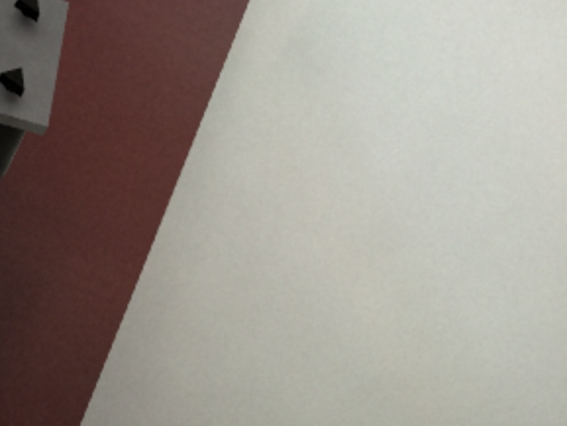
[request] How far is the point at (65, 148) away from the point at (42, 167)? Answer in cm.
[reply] Looks like 1.4 cm.
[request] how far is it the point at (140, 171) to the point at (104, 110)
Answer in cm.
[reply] They're about 3.1 cm apart.
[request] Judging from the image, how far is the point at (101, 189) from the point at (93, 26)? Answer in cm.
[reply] Best guess: 8.8 cm.
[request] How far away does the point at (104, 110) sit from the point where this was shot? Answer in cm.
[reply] It's 34.9 cm away.
